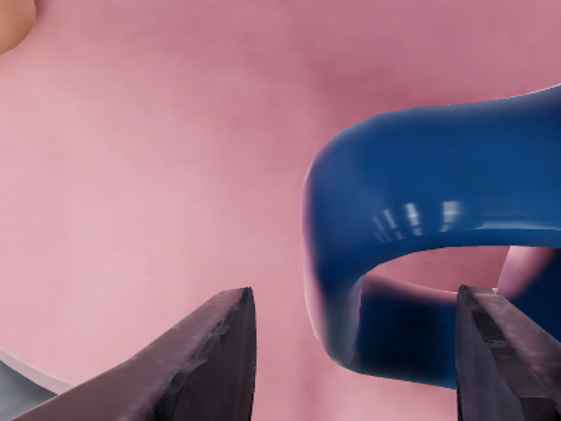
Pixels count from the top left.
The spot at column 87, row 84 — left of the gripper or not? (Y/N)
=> Y
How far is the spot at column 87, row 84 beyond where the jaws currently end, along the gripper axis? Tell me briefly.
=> About 9.9 centimeters, forward only.
